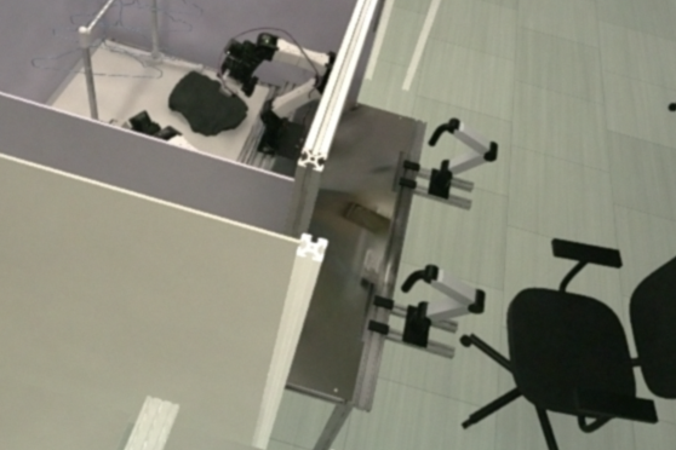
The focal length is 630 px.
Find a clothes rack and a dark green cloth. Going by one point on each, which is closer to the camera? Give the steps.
Clothes rack: pixel (95, 114), depth ≈ 202.9 cm
Dark green cloth: pixel (206, 116), depth ≈ 233.0 cm
Depths: 202.9 < 233.0
Closer to the camera: clothes rack
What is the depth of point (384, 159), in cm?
238.4
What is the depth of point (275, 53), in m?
2.02
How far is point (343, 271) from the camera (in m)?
2.04
